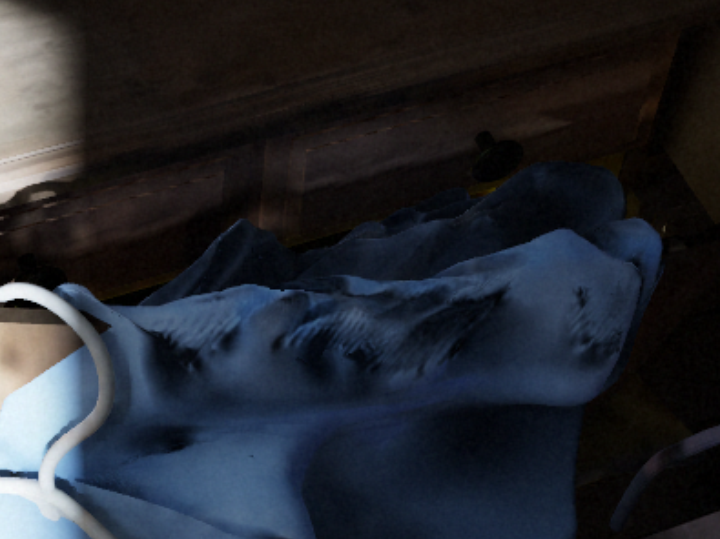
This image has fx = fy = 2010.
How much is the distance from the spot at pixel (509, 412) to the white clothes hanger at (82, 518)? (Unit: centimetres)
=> 20.6
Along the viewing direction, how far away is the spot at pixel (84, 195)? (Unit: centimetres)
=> 100.3
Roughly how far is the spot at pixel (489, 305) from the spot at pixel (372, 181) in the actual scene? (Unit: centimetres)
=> 25.1
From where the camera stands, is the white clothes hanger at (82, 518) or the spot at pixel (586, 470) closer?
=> white clothes hanger at (82, 518)
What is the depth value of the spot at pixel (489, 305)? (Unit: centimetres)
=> 84.9
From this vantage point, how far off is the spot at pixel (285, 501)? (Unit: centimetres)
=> 87.1
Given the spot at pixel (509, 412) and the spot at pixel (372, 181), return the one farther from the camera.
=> spot at pixel (372, 181)
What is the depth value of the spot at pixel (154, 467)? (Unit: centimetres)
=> 90.1
